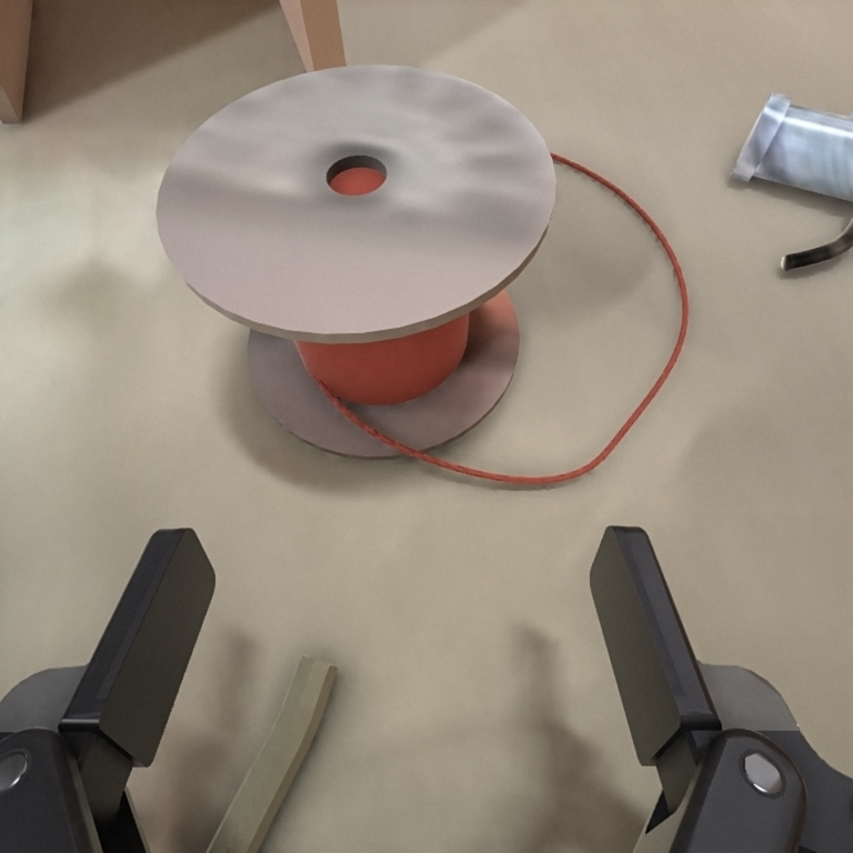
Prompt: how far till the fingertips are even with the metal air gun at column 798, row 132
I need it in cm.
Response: About 18.4 centimeters, forward only.

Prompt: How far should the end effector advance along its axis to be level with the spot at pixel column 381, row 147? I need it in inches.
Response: Around 3.6 inches forward.

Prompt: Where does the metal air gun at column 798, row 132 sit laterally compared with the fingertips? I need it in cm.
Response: Best guess: 17.8 centimeters right.

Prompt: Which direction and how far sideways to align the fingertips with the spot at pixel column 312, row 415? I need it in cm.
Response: It comes to 3.9 centimeters left.

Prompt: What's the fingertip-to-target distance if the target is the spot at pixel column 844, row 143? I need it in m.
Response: My estimate: 0.265 meters.

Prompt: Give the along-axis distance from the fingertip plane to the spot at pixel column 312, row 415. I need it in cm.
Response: 7.1 centimeters in the pointing direction.

